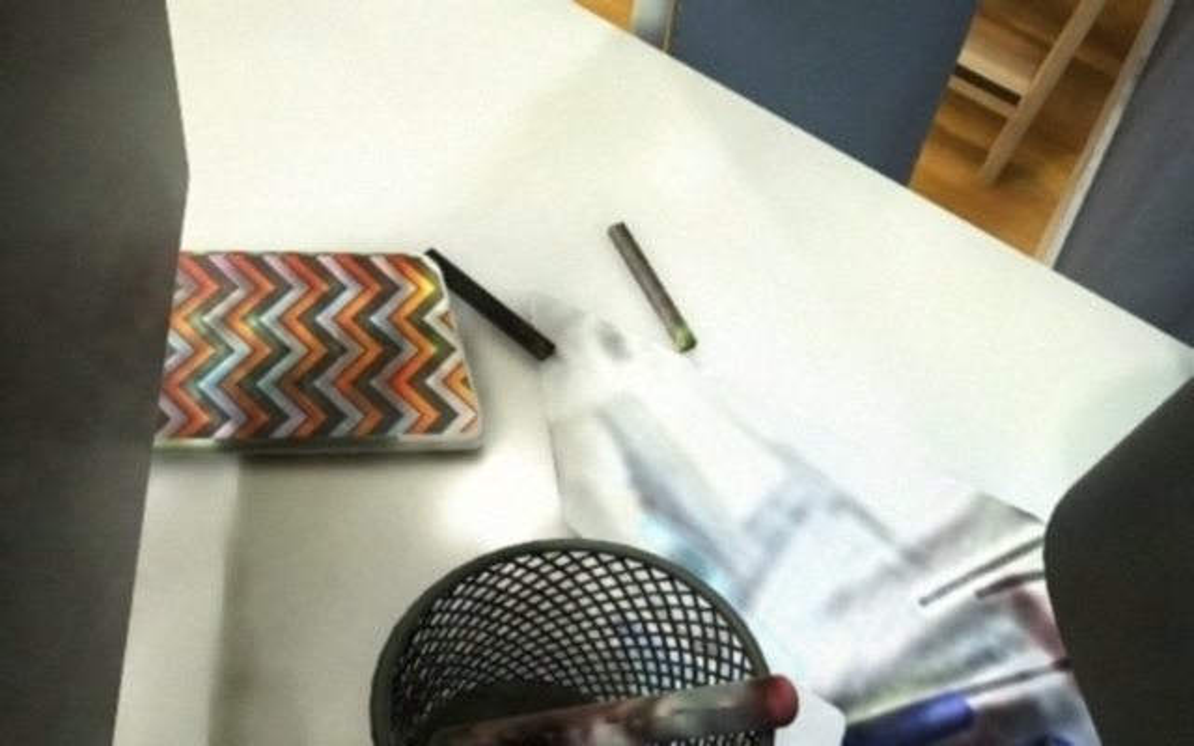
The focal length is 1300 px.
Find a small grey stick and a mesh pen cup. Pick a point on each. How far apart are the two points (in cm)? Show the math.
Small grey stick: pixel (624, 237), depth ~ 53.1 cm
Mesh pen cup: pixel (405, 717), depth ~ 38.4 cm
Gap in the image plane ~ 17.1 cm
Depth gap = 53.1 - 38.4 = 14.7 cm
Distance = sqrt(gap in the image plane**2 + depth gap**2) = sqrt(17.1**2 + 14.7**2) = 22.5 cm
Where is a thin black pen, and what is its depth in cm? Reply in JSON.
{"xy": [471, 290], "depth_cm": 50.2}
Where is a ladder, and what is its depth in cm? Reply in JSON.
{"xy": [1017, 88], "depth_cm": 160.5}
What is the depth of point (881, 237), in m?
0.566
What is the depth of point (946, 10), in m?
0.874
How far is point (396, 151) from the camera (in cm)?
53.9
